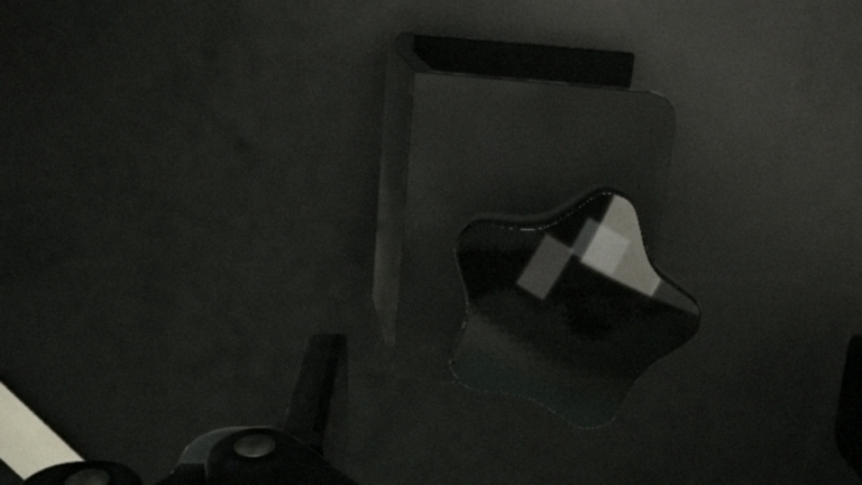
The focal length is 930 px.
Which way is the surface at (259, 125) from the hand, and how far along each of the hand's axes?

84 mm left; 13 mm up; 148 mm forward.

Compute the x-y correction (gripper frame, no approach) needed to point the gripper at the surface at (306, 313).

71 mm left; 53 mm down.

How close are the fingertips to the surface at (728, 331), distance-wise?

163 mm.

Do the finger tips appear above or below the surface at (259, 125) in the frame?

Below.

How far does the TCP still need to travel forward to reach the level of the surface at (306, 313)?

147 mm.

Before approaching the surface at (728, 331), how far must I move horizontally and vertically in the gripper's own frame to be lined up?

74 mm right; 55 mm down.

